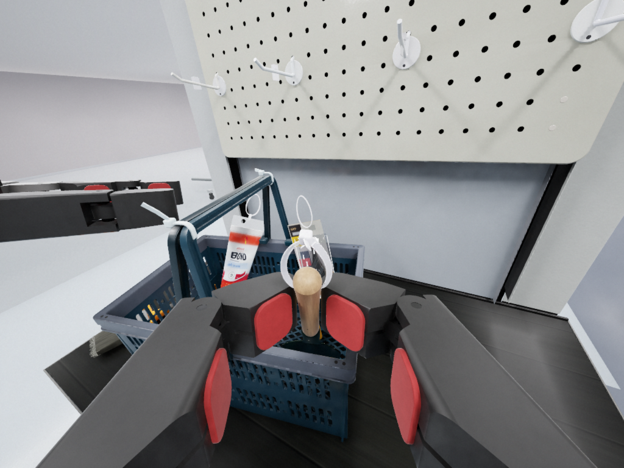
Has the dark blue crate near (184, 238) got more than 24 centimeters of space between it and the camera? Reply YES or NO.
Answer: NO
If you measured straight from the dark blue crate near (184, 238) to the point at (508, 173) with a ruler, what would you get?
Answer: 42.9 centimeters
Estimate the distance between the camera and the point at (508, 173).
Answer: 32.7 centimeters
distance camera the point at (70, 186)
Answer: 29.9 centimeters
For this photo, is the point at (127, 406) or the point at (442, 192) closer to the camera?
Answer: the point at (127, 406)
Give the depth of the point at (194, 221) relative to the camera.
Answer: 17.8 centimeters
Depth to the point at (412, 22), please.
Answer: 27.7 centimeters
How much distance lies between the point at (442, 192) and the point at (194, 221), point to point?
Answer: 38.0 centimeters
